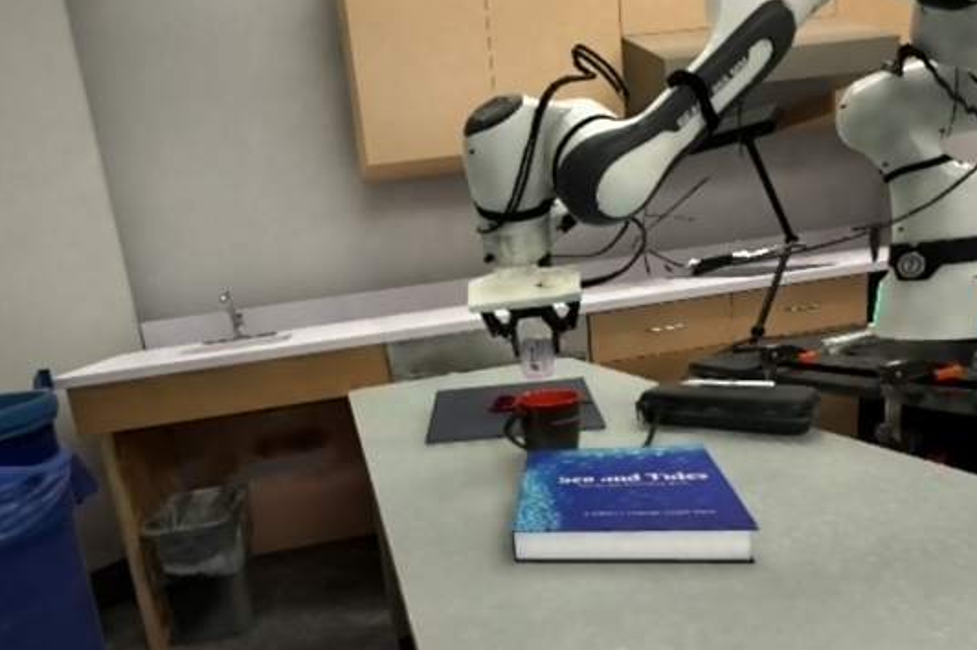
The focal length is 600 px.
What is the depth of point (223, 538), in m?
1.784
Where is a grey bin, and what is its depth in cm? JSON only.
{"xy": [208, 533], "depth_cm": 177.1}
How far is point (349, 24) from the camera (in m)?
1.829
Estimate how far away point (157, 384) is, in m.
1.664
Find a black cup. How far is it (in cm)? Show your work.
Pixel: (542, 432)
Endpoints: (505, 421), (580, 421)
Apparent size = 580 − 505 = 75 px
Real size ≈ 10.2 cm
Depth = focal length × real size / apparent size = 600 × 10.2 / 75 = 81.6 cm
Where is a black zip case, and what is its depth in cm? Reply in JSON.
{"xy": [693, 408], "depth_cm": 87.9}
